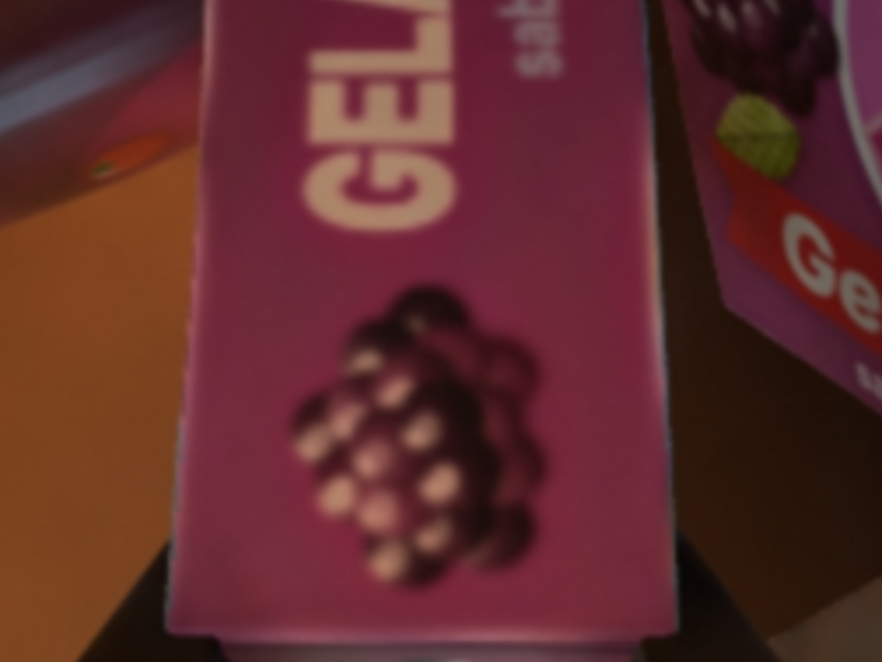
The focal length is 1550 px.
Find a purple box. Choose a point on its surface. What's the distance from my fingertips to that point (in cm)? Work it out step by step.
Where the fingertips would meet: pixel (427, 538), depth ≈ 10.3 cm
Purple box: pixel (488, 506), depth ≈ 7.9 cm
Ahead = object depth - fingertip depth = 7.9 - 10.3 = -2.4 cm
Right of the fingertips ≈ 0.3 cm
Down from the fingertips ≈ -0.3 cm
Total distance = √(ahead² + right² + down²) = √((-2.4)² + 0.3² + (-0.3)²) = 2.4 cm
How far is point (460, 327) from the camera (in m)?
0.08
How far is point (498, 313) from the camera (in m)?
0.08
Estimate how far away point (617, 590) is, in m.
0.08
